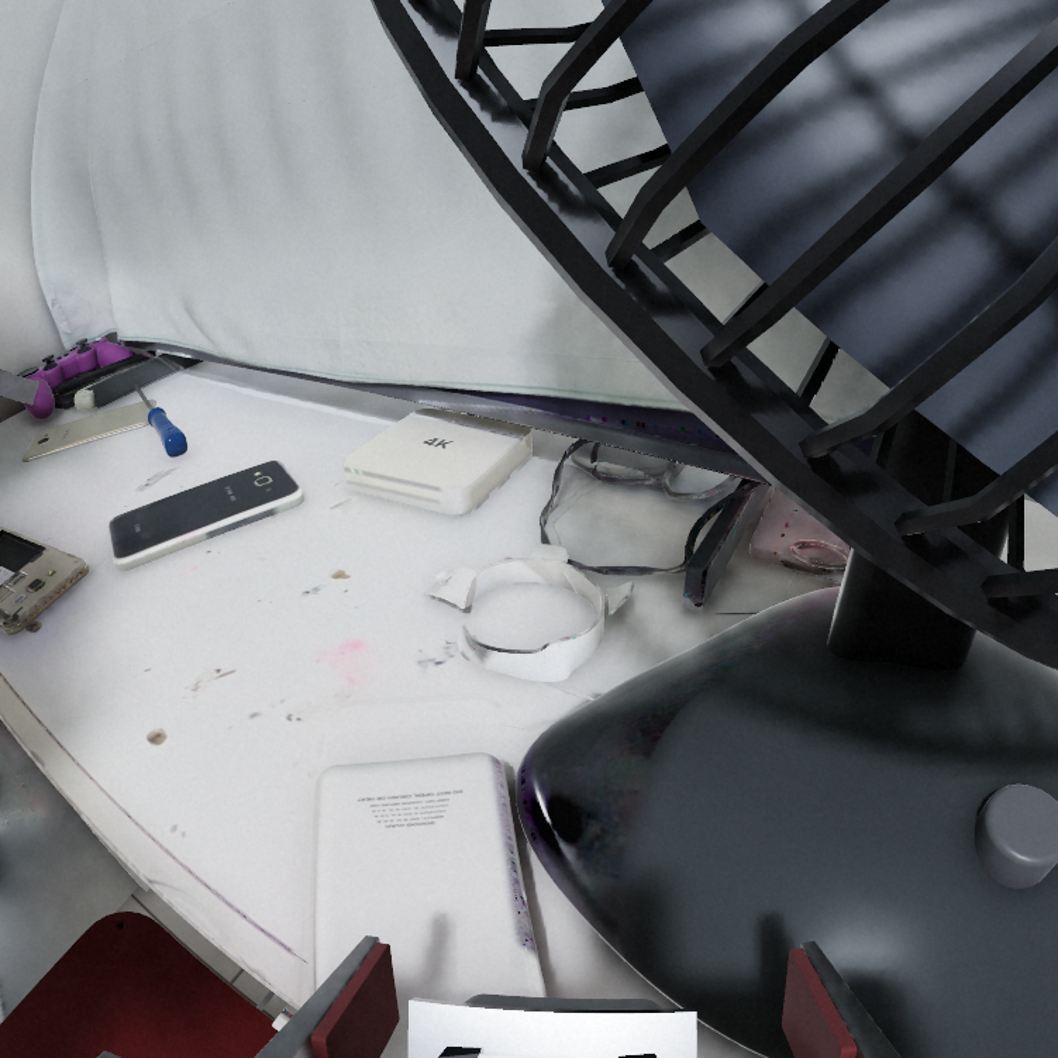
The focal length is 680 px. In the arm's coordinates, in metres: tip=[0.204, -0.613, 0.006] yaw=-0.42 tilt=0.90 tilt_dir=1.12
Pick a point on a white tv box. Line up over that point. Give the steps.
White tv box: pixel (445, 475)
Going straight down, the gripper lands at: (588, 1056)
Gap right in the image ≈ -0.101 m
Gap up in the image ≈ 0.328 m
Image right, in the arm's axes = (cos(yaw), sin(yaw)) = (cos(-0.42), sin(-0.42)) = (0.913, -0.408)
Image up, in the arm's axes = (-sin(yaw), cos(yaw)) = (0.408, 0.913)
Move = gap right * image right + gap up * image up = -0.101 * (0.913, -0.408) + 0.328 * (0.408, 0.913) = (0.042, 0.341) m
Goal = tip + move = (0.204, -0.613) + (0.042, 0.341) = (0.246, -0.272) m
Length of the move = sqrt(0.042^2 + 0.341^2) = 0.344 m
Lined up already (within 0.02 m)? 0.344 >= 0.02, so no
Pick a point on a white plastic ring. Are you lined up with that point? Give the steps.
White plastic ring: pixel (562, 652)
Going straight down, the gripper lands at: (588, 1056)
Gap right in the image ≈ -0.015 m
Gap up in the image ≈ 0.178 m
Image right, in the arm's axes = (cos(yaw), sin(yaw)) = (cos(-0.42), sin(-0.42)) = (0.913, -0.408)
Image up, in the arm's axes = (-sin(yaw), cos(yaw)) = (0.408, 0.913)
Move = gap right * image right + gap up * image up = -0.015 * (0.913, -0.408) + 0.178 * (0.408, 0.913) = (0.059, 0.169) m
Goal = tip + move = (0.204, -0.613) + (0.059, 0.169) = (0.263, -0.444) m
Length of the move = sqrt(0.059^2 + 0.169^2) = 0.179 m
Lined up (within 0.02 m)? 0.179 >= 0.02, so no
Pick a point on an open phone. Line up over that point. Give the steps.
Open phone: pixel (16, 588)
Going straight down, the gripper lands at: (588, 1056)
Gap right in the image ≈ -0.384 m
Gap up in the image ≈ 0.199 m
Image right, in the arm's axes = (cos(yaw), sin(yaw)) = (cos(-0.42), sin(-0.42)) = (0.913, -0.408)
Image up, in the arm's axes = (-sin(yaw), cos(yaw)) = (0.408, 0.913)
Move = gap right * image right + gap up * image up = -0.384 * (0.913, -0.408) + 0.199 * (0.408, 0.913) = (-0.269, 0.338) m
Goal = tip + move = (0.204, -0.613) + (-0.269, 0.338) = (-0.065, -0.275) m
Length of the move = sqrt((-0.269)^2 + 0.338^2) = 0.432 m
Lined up already (within 0.02 m)? 0.432 >= 0.02, so no
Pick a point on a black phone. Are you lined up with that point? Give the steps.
Black phone: pixel (254, 502)
Going straight down, the gripper lands at: (588, 1056)
Gap right in the image ≈ -0.237 m
Gap up in the image ≈ 0.310 m
Image right, in the arm's axes = (cos(yaw), sin(yaw)) = (cos(-0.42), sin(-0.42)) = (0.913, -0.408)
Image up, in the arm's axes = (-sin(yaw), cos(yaw)) = (0.408, 0.913)
Move = gap right * image right + gap up * image up = -0.237 * (0.913, -0.408) + 0.310 * (0.408, 0.913) = (-0.090, 0.380) m
Goal = tip + move = (0.204, -0.613) + (-0.090, 0.380) = (0.114, -0.233) m
Length of the move = sqrt((-0.090)^2 + 0.380^2) = 0.391 m
Lined up (within 0.02 m)? 0.391 >= 0.02, so no
